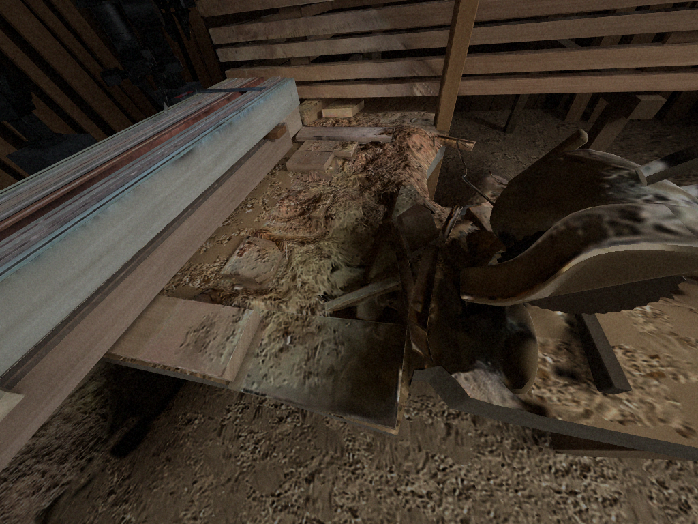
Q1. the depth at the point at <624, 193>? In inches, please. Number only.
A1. 11.7

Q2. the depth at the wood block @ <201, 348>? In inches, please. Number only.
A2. 16.1

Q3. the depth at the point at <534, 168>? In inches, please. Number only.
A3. 15.6

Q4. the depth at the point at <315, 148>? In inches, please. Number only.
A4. 35.5

